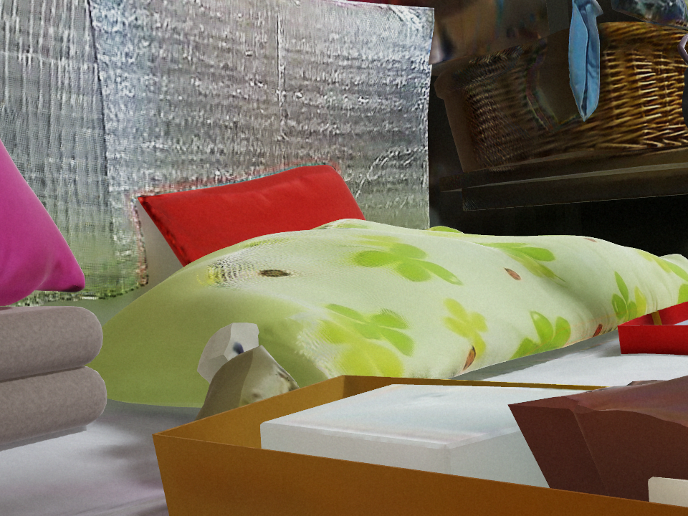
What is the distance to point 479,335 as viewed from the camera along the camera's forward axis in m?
0.90

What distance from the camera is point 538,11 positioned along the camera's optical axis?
1.99m

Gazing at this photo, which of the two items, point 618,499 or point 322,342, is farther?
point 322,342

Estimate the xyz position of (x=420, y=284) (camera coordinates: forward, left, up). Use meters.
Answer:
(0.906, -0.071, -0.024)

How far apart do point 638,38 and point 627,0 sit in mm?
65

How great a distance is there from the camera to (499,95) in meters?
1.69

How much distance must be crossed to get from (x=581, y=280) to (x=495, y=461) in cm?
70.6

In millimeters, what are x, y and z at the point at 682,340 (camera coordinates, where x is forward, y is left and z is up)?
(959, -333, -81)

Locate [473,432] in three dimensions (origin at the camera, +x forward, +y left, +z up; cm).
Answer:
(46.4, -6.2, -8.3)

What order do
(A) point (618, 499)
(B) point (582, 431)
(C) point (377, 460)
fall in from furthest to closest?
1. (C) point (377, 460)
2. (B) point (582, 431)
3. (A) point (618, 499)

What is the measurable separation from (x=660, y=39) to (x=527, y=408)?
133.7cm

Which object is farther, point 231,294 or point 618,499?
point 231,294

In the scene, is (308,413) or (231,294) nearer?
(308,413)

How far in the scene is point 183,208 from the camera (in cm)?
142.1

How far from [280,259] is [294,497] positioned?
0.52 m

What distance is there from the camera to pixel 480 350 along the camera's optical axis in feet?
2.94

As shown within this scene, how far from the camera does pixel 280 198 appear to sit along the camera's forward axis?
5.057ft

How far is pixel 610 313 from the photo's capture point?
1128 mm

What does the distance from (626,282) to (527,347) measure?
0.965 feet

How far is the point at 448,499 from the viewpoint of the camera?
1.235ft

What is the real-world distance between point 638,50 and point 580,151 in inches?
7.59

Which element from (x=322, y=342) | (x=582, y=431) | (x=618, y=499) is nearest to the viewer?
(x=618, y=499)

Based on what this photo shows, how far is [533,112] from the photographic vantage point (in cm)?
165.7
